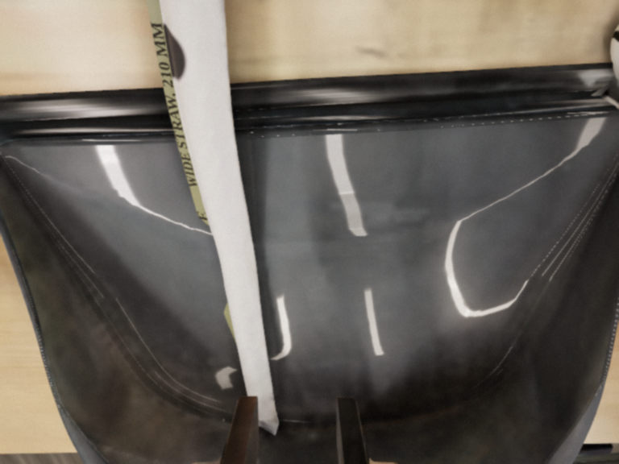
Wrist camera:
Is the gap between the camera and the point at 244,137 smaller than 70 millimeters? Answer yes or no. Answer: no
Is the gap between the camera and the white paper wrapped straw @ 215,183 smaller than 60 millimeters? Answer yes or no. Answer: no
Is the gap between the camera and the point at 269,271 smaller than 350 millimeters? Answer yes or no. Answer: yes
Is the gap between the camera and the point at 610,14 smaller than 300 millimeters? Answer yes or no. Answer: yes
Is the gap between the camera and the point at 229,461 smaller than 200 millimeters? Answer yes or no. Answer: yes
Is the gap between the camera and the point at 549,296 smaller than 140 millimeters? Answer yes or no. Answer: no
